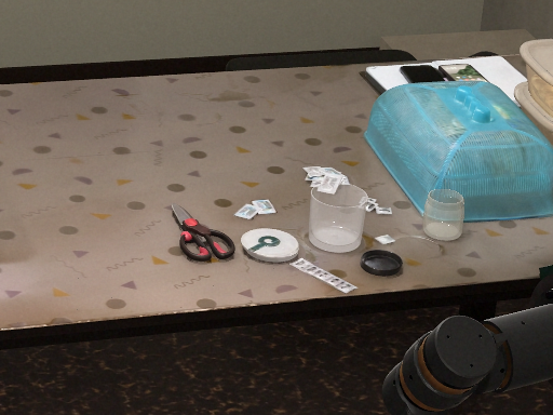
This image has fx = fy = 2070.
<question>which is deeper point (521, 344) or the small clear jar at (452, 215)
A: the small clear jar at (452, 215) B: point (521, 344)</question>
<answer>A</answer>
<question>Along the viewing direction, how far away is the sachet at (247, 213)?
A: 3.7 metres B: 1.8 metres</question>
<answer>A</answer>
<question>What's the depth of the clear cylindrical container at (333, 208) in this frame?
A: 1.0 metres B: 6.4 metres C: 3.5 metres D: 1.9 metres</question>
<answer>C</answer>
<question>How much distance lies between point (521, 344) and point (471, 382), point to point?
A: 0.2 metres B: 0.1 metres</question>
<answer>B</answer>
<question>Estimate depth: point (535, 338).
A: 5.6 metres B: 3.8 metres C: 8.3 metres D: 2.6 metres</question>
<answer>D</answer>
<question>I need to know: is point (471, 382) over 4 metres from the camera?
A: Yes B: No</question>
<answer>B</answer>
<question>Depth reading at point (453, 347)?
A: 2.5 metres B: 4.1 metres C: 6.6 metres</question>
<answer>A</answer>
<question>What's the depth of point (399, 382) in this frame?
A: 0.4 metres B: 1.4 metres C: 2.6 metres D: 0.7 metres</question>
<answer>C</answer>
